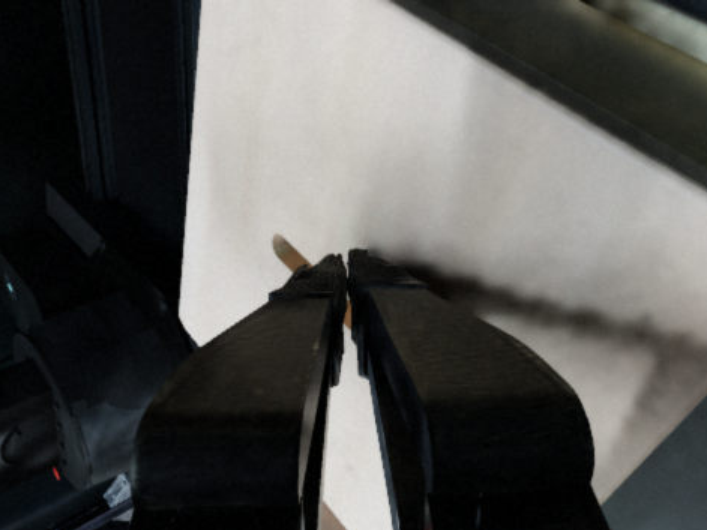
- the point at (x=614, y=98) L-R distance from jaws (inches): right 2
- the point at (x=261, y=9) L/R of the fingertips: left
